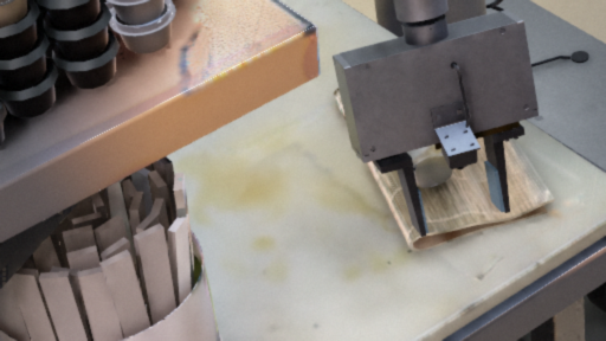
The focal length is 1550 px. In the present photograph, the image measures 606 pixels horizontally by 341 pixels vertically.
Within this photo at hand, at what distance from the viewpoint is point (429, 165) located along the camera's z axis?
1381 mm

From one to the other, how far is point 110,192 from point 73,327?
4.38 inches

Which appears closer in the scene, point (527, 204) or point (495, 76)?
point (495, 76)

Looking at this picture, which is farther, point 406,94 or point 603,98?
point 603,98

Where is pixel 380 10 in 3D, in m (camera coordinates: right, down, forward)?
(0.109, -0.225, 2.170)

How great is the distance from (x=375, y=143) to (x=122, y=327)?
27.3 centimetres

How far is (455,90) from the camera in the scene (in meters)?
1.25

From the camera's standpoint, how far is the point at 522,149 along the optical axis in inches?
56.93

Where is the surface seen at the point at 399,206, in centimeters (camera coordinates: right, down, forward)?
(8.6, 3.2, 138.1)

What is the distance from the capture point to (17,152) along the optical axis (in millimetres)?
981

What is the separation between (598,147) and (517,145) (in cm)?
84.6

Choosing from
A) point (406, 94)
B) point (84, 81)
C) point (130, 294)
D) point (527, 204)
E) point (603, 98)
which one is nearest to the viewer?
point (84, 81)

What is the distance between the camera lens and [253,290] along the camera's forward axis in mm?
1349

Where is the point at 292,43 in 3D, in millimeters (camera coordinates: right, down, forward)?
(-7, -86, 1042)

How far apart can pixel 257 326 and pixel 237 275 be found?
6.9 cm

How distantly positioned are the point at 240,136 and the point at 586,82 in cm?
98.8

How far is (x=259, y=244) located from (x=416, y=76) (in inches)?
9.74

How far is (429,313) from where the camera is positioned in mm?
1299

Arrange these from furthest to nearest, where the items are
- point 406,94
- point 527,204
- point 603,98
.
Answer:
1. point 603,98
2. point 527,204
3. point 406,94

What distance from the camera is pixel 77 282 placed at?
1.08m

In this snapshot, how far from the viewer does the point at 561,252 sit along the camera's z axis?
1.34m

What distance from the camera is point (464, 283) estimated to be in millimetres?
1320

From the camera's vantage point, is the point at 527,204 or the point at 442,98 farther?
the point at 527,204
